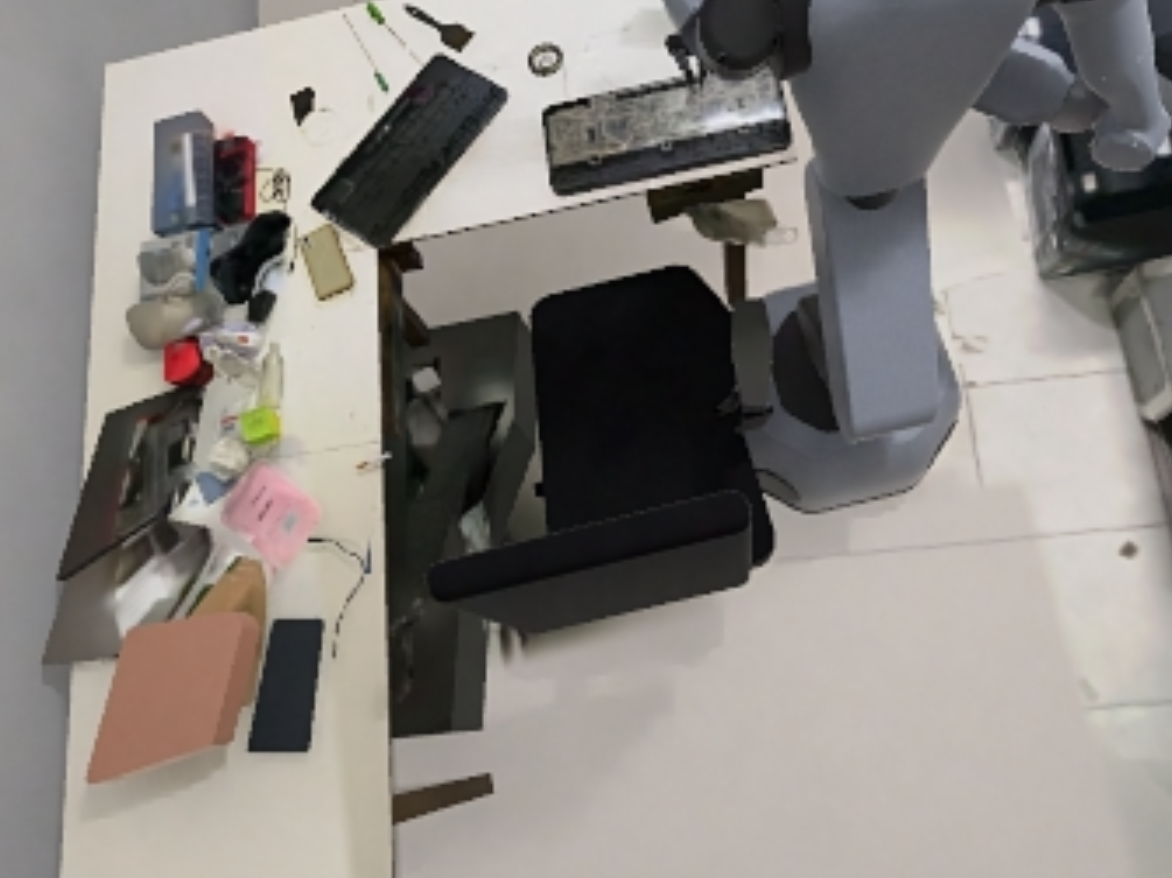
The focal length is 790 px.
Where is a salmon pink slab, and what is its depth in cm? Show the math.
Pixel: (145, 711)
Endpoints: (112, 684), (237, 715)
Size in pixels = √((237 - 112)² + (715 - 684)²) = 129 px
Actual size ≈ 21.1 cm
Depth = focal length × actual size / size in pixels = 790 × 21.1 / 129 = 129.2 cm
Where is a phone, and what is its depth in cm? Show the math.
Pixel: (285, 697)
Endpoints: (278, 751), (294, 619)
Size in pixels = √((294 - 278)² + (751 - 619)²) = 133 px
Actual size ≈ 21.7 cm
Depth = focal length × actual size / size in pixels = 790 × 21.7 / 133 = 128.9 cm
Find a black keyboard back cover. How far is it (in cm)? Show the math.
Pixel: (435, 127)
Endpoints: (343, 230), (475, 70)
Size in pixels = √((475 - 343)² + (230 - 70)²) = 207 px
Actual size ≈ 42.1 cm
Depth = focal length × actual size / size in pixels = 790 × 42.1 / 207 = 160.7 cm
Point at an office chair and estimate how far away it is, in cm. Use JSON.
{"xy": [662, 362], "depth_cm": 166.2}
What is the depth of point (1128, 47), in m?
1.013
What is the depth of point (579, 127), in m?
1.497
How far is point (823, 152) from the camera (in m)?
1.115
